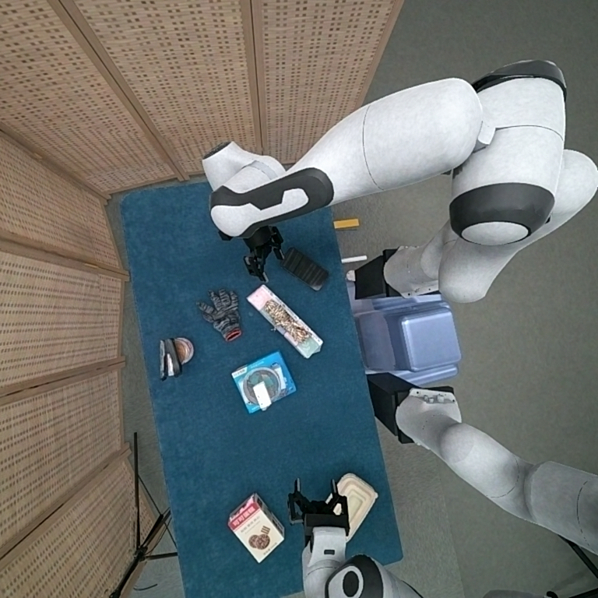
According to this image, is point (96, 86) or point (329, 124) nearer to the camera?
point (96, 86)

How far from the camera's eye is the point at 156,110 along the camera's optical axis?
3.727ft

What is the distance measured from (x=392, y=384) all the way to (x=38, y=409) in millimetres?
1343

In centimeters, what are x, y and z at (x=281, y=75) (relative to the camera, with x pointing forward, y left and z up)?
(107.8, 7.0, 88.9)

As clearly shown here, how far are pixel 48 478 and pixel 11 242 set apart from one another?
2.852ft

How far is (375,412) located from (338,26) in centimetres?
142.7

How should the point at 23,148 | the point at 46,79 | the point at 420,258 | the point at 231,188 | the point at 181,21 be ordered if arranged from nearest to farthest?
the point at 231,188
the point at 420,258
the point at 181,21
the point at 46,79
the point at 23,148

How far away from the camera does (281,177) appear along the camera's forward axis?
1.289 ft

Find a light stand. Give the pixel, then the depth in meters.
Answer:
(142, 554), 1.169 meters

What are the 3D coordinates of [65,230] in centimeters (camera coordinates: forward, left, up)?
(119.0, 102.6, 30.0)

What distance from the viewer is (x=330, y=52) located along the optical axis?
3.325 ft

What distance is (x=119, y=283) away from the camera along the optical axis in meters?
1.518

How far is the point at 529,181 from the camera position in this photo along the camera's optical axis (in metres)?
0.289

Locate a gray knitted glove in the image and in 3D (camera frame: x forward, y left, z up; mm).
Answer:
(230, 324), at (897, 229, -84)

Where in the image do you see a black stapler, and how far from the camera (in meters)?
(173,355), 0.808 meters

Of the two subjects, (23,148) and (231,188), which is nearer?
(231,188)

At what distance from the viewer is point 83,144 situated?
119.7cm

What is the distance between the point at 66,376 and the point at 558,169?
158.9cm

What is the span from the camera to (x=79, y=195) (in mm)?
1376

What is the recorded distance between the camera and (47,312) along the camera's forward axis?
1038 mm
